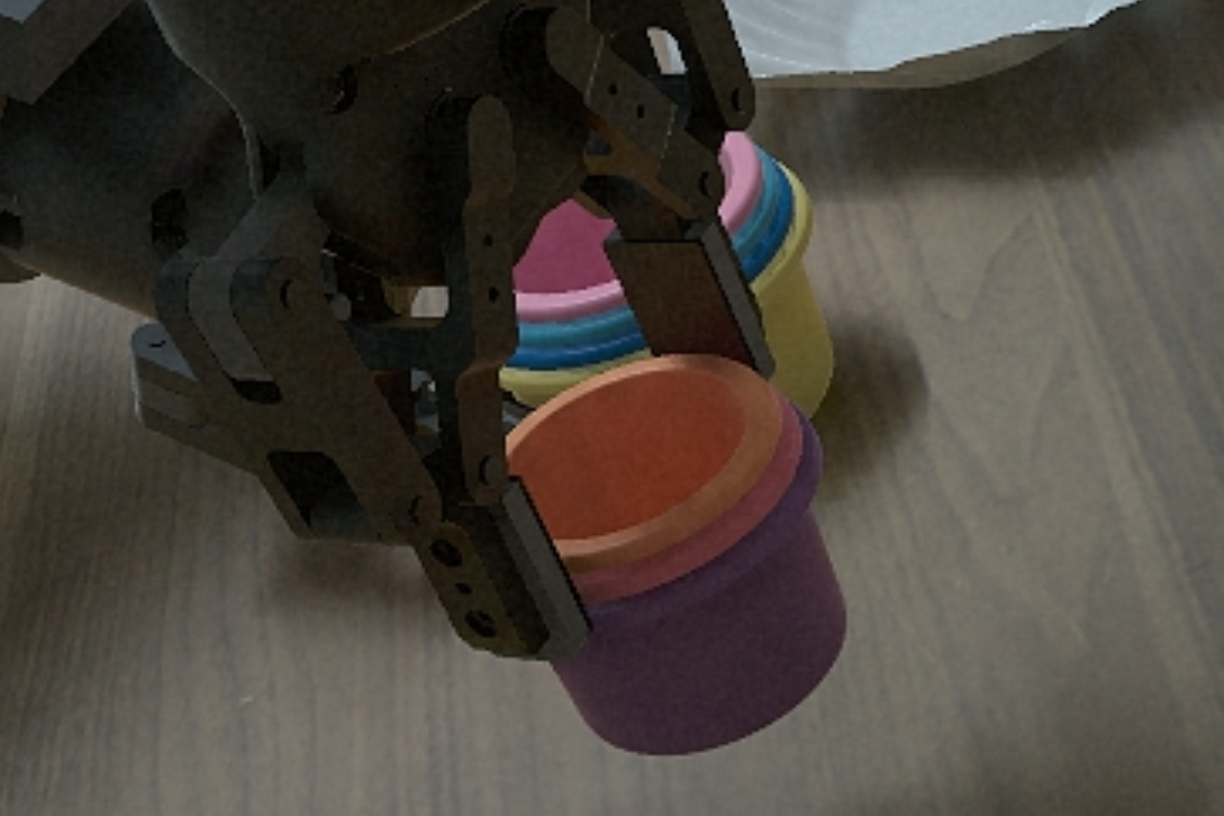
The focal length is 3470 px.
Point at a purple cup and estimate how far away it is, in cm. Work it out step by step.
Location: (746, 662)
Edges: (607, 741), (819, 525)
Size in the image = √((819 - 607)² + (741 - 525)²) = 303 px
Actual size ≈ 5.6 cm
Distance from the camera = focal length · actual size / size in the image = 3470 · 5.6 / 303 = 64.1 cm
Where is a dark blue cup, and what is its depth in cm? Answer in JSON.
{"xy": [585, 355], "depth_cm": 76.1}
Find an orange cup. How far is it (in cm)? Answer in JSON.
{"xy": [622, 493], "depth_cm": 66.2}
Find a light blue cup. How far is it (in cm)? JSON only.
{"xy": [561, 335], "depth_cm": 76.2}
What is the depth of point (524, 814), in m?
0.721
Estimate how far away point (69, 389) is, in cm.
94.6
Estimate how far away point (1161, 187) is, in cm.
81.8
